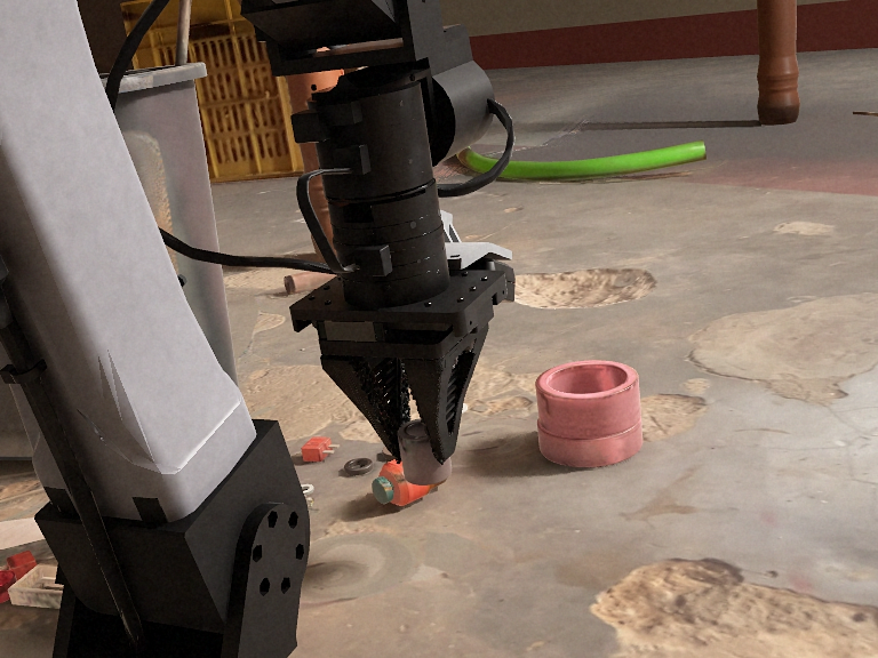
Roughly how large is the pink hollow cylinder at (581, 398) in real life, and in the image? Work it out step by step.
True size ≈ 6.9 cm
Edges: (537, 402), (640, 395)
Size in the image = √((640 − 537)² + (402 − 395)²) = 103 px
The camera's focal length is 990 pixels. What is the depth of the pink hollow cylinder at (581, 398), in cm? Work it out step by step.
Depth = focal length × true size / size in the image = 990 × 6.9 / 103 = 66.3 cm
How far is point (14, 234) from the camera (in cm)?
28.0
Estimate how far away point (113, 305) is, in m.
0.303
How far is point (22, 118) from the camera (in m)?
0.271
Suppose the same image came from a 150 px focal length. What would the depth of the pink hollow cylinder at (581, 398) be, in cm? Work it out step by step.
Depth = focal length × true size / size in the image = 150 × 6.9 / 103 = 10.0 cm
